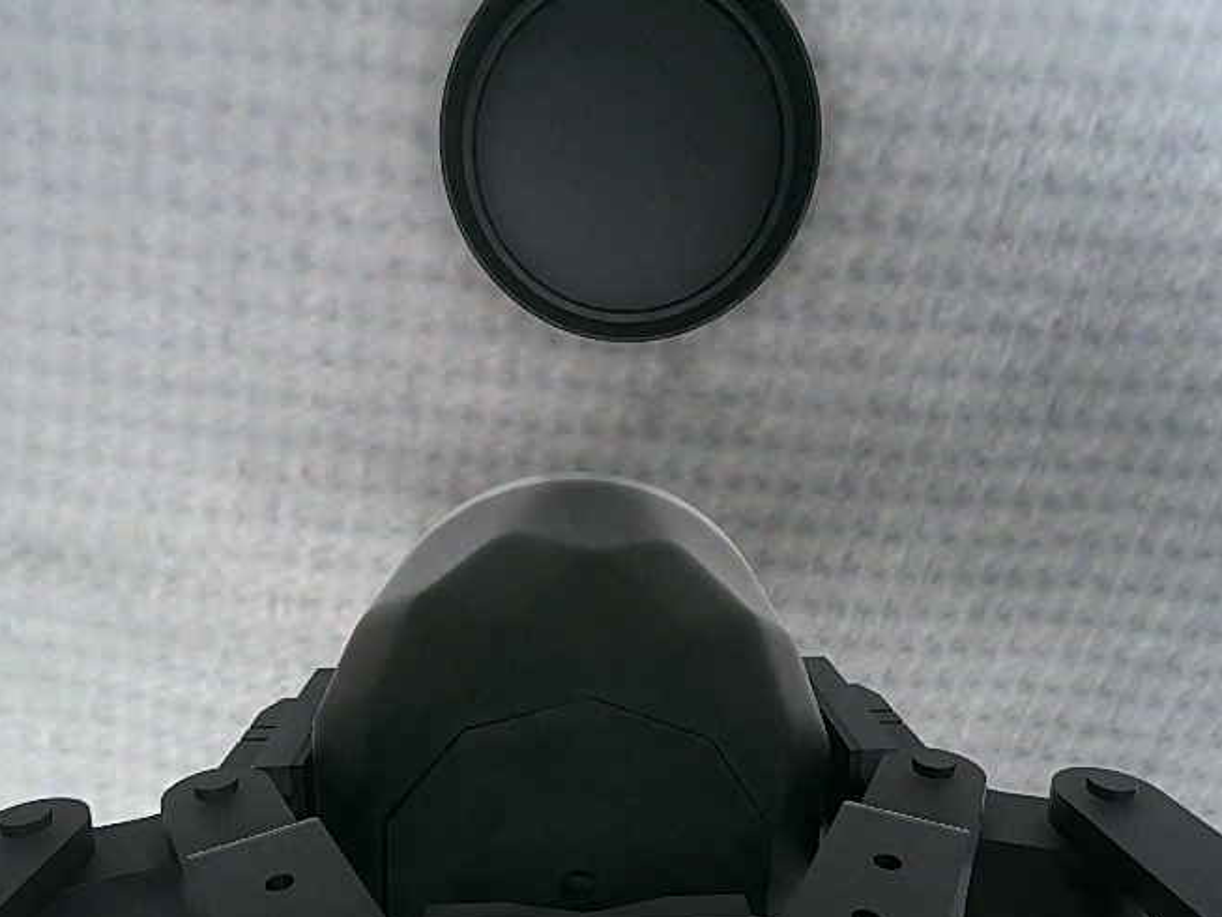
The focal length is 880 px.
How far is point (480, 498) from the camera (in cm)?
15.2
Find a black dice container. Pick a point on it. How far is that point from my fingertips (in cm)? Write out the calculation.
Where the fingertips would meet: pixel (574, 713), depth ~ 15.1 cm
Black dice container: pixel (620, 128), depth ~ 20.2 cm
Forward = object depth - fingertip depth = 20.2 - 15.1 = 5.1 cm
Right of the fingertips ~ 0.9 cm
Down from the fingertips ~ -12.5 cm
Distance = sqrt(forward**2 + right**2 + down**2) = sqrt(5.1**2 + 0.9**2 + (-12.5)**2) = 13.5 cm
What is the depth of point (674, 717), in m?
0.098
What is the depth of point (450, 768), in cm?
9.8
